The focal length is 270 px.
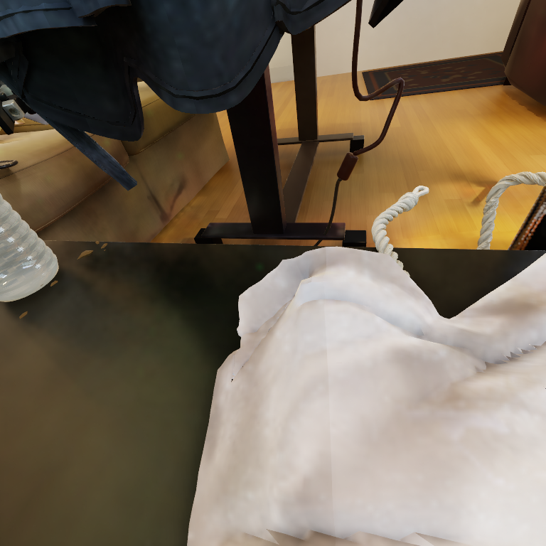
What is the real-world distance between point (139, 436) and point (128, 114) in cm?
30.0

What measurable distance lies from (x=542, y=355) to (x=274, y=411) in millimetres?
105

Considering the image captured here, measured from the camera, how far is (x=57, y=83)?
0.25 m

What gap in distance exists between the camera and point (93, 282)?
23.9 cm

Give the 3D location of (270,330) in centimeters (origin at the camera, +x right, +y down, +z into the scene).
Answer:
(-0.1, 2.9, 13.7)

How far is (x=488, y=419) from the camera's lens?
7.5 centimetres

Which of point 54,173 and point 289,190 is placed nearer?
point 54,173

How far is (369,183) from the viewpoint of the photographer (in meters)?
1.20

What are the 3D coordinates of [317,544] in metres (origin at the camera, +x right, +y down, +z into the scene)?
(0.012, 0.072, 0.071)

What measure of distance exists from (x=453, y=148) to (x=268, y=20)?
1486 mm

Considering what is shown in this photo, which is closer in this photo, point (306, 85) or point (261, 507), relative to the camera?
point (261, 507)

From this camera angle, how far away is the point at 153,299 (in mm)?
212

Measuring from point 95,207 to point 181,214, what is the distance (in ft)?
1.43

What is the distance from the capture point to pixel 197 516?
0.308ft

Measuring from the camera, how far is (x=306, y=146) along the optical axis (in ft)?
4.56

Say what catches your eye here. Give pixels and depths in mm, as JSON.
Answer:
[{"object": "twisted rope", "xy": [488, 232], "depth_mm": 267}]

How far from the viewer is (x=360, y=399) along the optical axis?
0.08 meters

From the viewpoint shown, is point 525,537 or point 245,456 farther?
point 245,456
